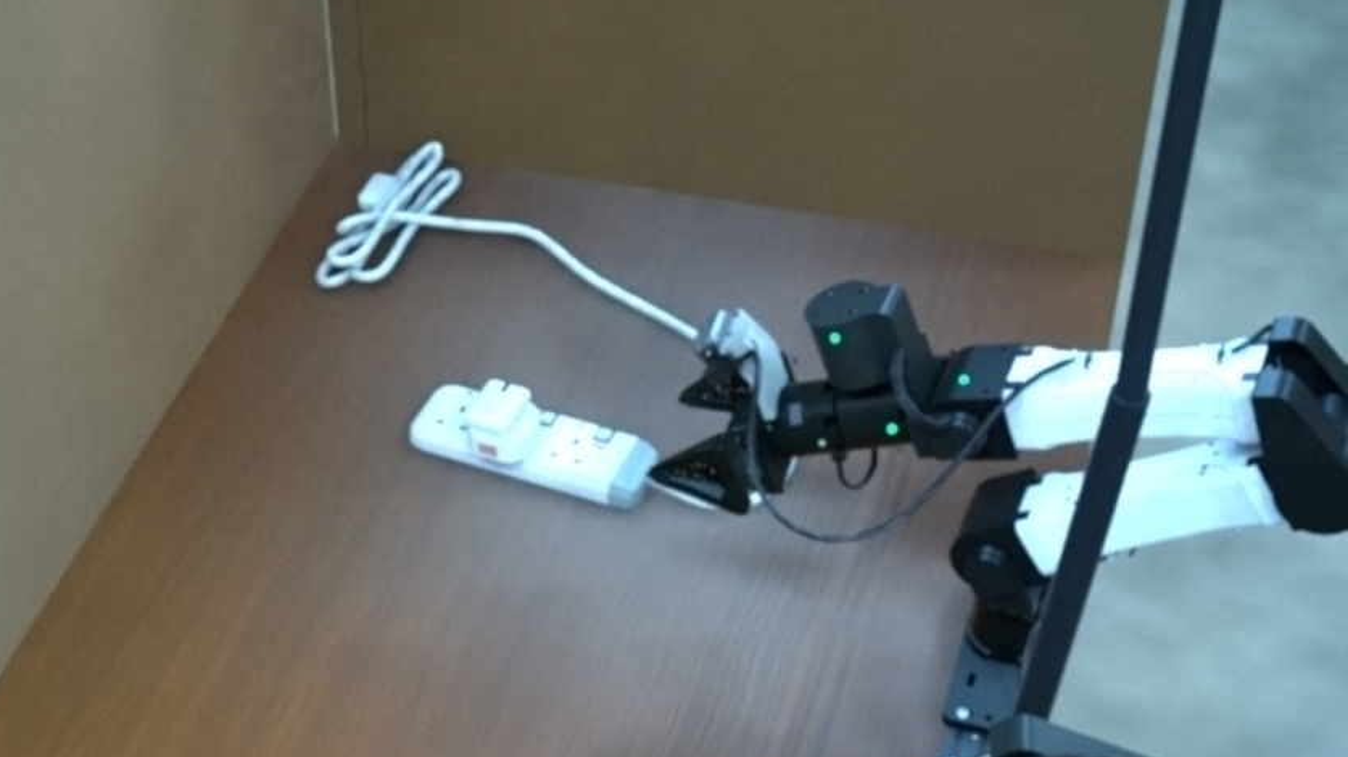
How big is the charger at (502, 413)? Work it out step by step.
Actual span ≈ 7.2 cm
Edges: (502, 382), (502, 462)
Span in the image = 462 − 382 = 80 px
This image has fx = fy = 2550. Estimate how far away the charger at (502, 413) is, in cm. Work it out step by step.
Distance = focal length × actual span / span in the image = 2550 × 7.2 / 80 = 229.5 cm
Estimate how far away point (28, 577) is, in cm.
206.3
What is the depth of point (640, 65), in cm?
241.6
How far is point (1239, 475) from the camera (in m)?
1.78
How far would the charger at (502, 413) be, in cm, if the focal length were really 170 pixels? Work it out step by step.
Distance = focal length × actual span / span in the image = 170 × 7.2 / 80 = 15.3 cm
